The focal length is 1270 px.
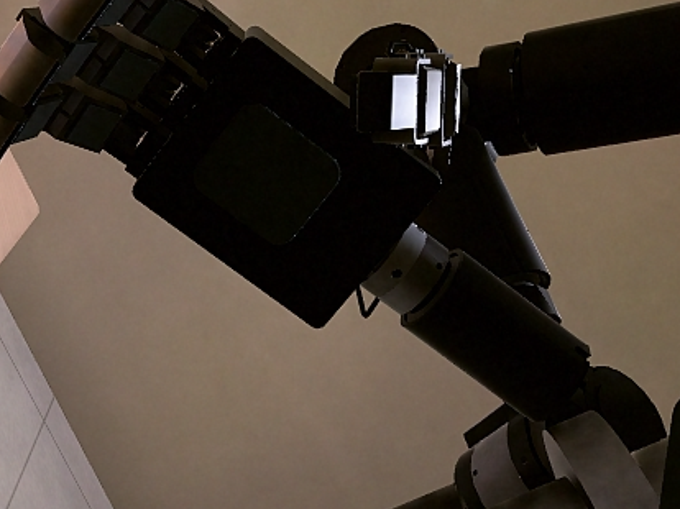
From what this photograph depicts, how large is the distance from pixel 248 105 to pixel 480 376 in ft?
0.61

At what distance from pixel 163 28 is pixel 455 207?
0.749 ft

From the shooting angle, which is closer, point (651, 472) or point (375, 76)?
point (651, 472)

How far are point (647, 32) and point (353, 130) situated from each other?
258 millimetres

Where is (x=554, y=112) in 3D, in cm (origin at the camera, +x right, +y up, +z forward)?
(13.4, 8.9, 81.0)

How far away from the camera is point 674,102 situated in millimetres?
787

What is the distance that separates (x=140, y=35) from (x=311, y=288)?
15.3cm

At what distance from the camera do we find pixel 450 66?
1.873ft

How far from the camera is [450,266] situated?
657 millimetres

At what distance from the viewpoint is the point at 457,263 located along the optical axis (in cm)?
66.2

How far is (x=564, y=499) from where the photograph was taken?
1.095 feet

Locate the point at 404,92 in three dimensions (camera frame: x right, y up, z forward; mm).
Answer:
(26, 65, 514)

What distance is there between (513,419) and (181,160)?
0.786ft

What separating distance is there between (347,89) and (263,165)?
0.722ft

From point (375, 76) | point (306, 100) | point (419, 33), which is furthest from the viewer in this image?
point (419, 33)

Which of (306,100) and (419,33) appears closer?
(306,100)

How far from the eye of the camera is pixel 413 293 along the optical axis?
645mm

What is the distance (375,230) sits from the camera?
638 millimetres

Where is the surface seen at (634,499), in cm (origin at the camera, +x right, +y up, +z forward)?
(6.9, -5.7, 30.1)

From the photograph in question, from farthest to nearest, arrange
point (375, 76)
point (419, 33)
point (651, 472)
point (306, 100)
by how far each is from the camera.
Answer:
point (419, 33), point (306, 100), point (375, 76), point (651, 472)

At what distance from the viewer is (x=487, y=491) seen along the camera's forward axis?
0.72 meters

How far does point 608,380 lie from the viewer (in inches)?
27.35
